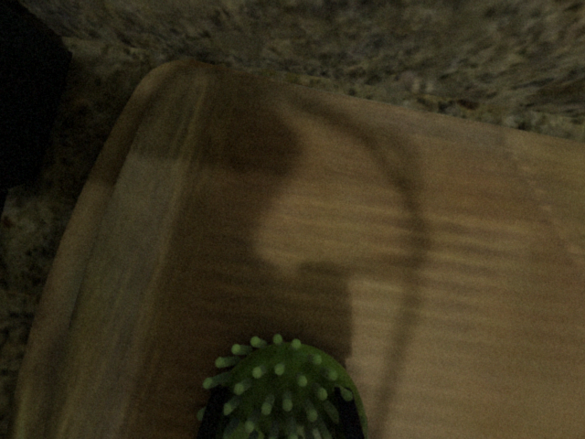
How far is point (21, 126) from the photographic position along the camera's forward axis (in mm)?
140

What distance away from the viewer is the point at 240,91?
129mm

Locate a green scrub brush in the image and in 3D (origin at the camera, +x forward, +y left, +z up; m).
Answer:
(271, 386), at (0.095, 0.009, -0.069)

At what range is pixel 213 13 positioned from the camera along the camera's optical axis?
0.13 metres

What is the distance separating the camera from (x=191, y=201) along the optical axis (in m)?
0.12

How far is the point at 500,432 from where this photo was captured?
0.382 feet

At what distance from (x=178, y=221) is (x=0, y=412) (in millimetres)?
173

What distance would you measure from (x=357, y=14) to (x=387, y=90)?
6.1 cm

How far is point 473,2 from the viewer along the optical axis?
10.7cm

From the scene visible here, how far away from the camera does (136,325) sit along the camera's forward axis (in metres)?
0.12

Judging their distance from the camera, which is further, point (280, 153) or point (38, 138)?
point (38, 138)

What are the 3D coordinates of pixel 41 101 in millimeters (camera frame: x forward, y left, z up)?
(148, 166, 78)

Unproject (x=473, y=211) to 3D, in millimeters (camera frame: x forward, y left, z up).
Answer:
(127, -97, 4)

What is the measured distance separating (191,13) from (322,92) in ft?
0.29

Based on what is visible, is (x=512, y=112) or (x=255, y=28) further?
(x=512, y=112)

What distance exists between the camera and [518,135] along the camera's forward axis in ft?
0.43

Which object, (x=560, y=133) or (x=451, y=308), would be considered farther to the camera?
(x=560, y=133)

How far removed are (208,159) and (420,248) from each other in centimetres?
12.3
